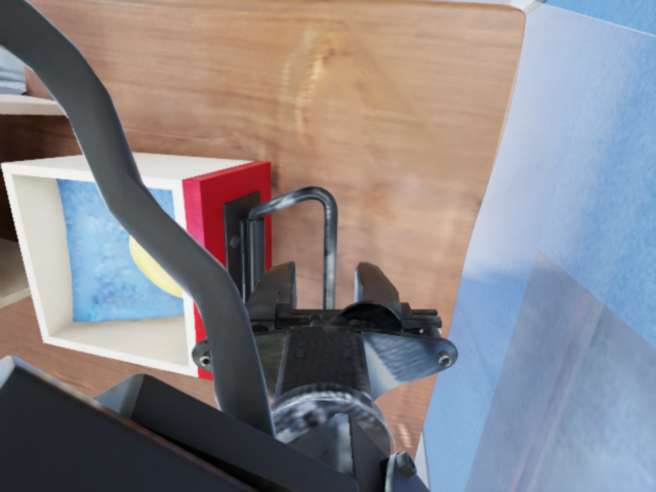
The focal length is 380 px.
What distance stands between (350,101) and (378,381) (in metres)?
0.166

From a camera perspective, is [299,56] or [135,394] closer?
[135,394]

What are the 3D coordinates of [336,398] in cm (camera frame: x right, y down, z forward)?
(0.2, 3.9, 9.9)

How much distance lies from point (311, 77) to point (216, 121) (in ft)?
0.239

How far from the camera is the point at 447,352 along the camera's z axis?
145mm

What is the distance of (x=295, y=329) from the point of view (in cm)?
14.4

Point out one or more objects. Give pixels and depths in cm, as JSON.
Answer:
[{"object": "open drawer", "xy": [135, 343], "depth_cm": 24.1}]

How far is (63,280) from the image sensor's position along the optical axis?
25.0 centimetres

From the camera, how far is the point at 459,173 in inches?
9.17

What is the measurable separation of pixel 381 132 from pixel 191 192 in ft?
0.395

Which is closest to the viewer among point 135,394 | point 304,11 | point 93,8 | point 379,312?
point 135,394

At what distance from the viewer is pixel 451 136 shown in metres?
0.228

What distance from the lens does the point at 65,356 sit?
37.6cm

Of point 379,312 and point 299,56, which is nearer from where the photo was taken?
point 379,312

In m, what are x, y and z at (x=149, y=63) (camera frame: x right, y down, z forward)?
(-0.122, -0.125, 0.263)

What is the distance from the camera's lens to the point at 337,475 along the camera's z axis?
0.032 m

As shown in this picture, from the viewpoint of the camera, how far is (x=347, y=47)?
0.748 ft

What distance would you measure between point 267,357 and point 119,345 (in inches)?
5.55
